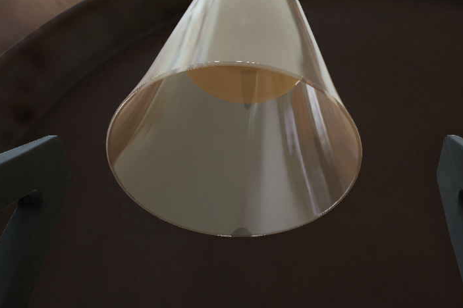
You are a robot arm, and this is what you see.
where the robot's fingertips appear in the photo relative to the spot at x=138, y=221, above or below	Above
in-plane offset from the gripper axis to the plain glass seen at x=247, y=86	Left 0.3 inches; down 0.9 inches
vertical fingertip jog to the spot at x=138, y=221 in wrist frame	Down 2.0 inches
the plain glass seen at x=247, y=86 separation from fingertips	3.2 inches
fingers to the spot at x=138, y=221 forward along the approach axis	1.0 inches
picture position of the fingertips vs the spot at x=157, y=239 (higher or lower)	Higher
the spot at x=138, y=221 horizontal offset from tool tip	Left 1.8 inches
